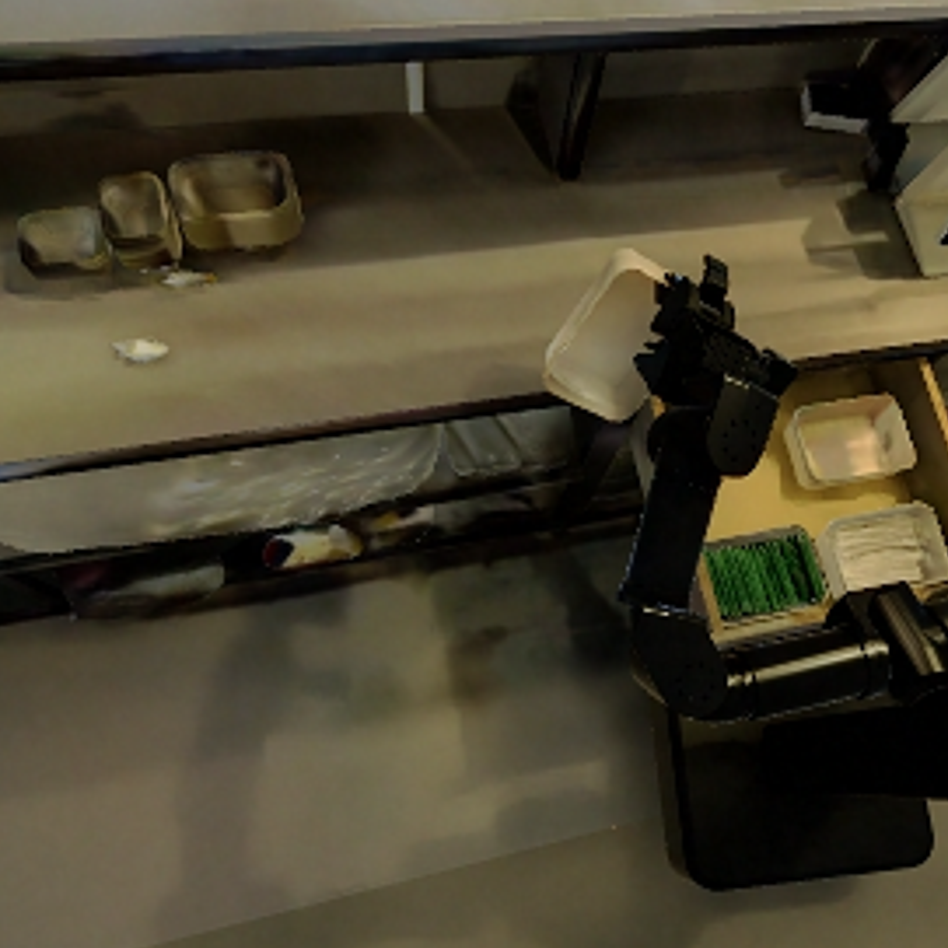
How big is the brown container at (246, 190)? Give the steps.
Real size ≈ 17.7 cm
Edge pixels: (172, 201), (297, 201)
Size in the image = 297 − 172 = 125 px
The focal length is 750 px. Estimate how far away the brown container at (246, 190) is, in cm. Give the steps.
Distance = focal length × real size ÷ size in the image = 750 × 17.7 ÷ 125 = 106.2 cm
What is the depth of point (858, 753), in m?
1.294
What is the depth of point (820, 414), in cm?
146.4
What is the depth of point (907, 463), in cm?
143.9
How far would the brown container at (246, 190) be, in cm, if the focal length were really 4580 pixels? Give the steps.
Distance = focal length × real size ÷ size in the image = 4580 × 17.7 ÷ 125 = 648.5 cm
